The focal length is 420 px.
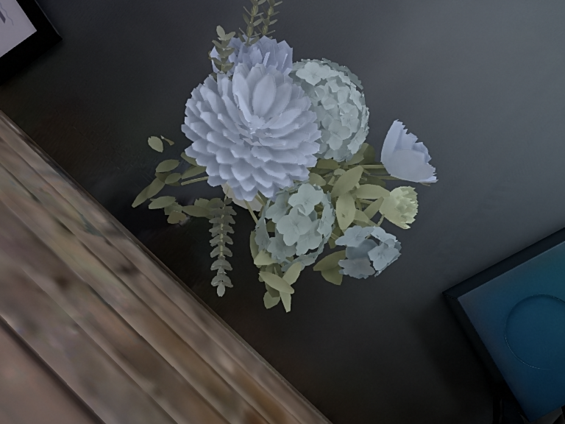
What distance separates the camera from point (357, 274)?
0.889ft

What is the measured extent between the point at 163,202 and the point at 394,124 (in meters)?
0.19

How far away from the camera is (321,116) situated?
11.56 inches

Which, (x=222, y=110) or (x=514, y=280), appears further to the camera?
(x=514, y=280)

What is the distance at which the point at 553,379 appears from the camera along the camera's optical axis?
454 millimetres

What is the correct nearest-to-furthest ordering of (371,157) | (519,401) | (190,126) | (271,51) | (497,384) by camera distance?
(190,126)
(271,51)
(371,157)
(519,401)
(497,384)

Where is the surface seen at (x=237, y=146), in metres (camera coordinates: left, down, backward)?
(0.029, -0.041, -0.263)

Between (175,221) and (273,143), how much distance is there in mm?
125

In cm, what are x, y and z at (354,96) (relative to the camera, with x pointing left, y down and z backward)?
(-5.4, -8.7, -31.1)

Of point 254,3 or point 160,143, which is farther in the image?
point 160,143

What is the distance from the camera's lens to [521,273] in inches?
18.29

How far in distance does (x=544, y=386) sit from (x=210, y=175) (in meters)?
0.44

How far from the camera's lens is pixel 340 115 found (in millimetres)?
303

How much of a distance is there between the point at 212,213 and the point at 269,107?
8.7 cm

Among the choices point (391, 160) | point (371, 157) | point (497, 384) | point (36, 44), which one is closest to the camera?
point (391, 160)

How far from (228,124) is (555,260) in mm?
407

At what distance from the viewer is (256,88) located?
0.26 meters

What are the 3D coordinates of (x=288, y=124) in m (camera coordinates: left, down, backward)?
(-0.004, -0.055, -0.264)

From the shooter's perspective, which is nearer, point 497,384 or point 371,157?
point 371,157

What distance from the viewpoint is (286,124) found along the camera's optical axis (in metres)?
0.26

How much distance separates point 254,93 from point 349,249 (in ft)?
0.39

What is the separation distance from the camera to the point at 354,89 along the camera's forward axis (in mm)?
317

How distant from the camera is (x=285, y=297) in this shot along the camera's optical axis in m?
0.26
